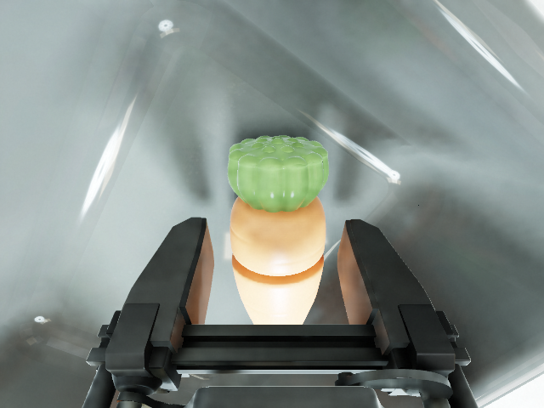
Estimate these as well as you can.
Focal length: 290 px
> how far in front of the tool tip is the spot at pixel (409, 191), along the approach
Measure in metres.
0.02
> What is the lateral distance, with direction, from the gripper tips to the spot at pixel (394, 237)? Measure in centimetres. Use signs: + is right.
5
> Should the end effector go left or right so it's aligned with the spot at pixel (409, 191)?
right
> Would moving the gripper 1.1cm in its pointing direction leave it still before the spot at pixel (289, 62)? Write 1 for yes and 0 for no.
1
